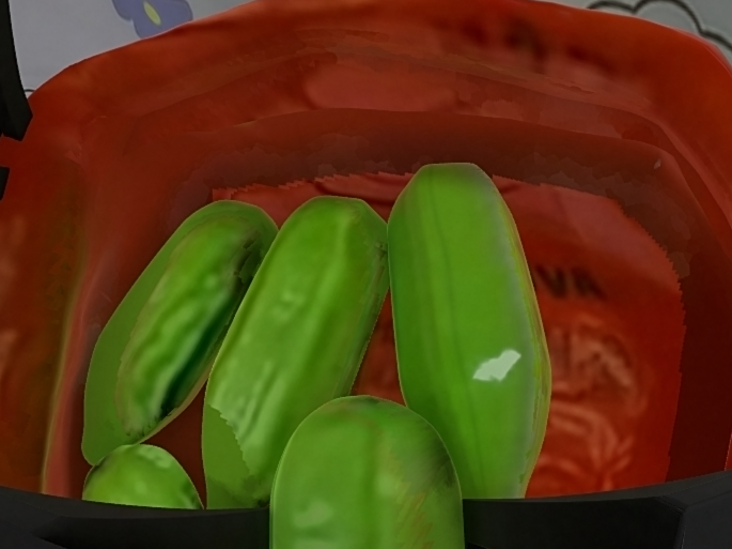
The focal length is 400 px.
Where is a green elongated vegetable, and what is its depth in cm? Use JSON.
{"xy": [496, 443], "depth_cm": 9.4}
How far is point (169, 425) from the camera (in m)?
0.154
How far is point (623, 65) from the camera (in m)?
0.071
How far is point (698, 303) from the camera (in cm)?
12.1
